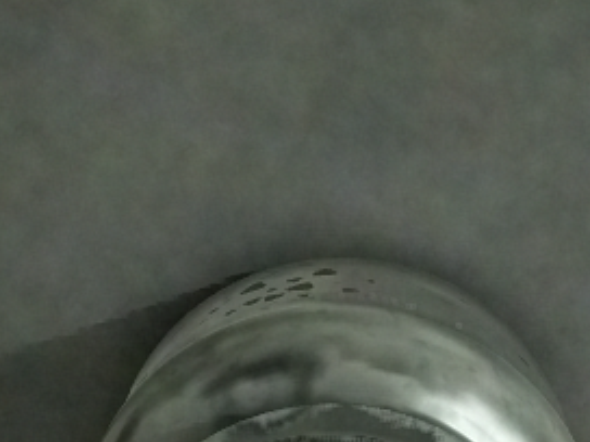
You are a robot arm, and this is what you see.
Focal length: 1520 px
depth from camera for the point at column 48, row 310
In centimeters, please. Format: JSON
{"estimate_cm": 25.9}

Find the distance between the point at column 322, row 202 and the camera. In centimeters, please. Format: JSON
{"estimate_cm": 25.2}

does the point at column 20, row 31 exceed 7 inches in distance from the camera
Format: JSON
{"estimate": true}

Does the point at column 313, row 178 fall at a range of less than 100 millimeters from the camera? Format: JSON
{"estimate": false}

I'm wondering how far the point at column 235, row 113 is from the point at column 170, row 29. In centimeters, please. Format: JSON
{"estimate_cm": 1.7}

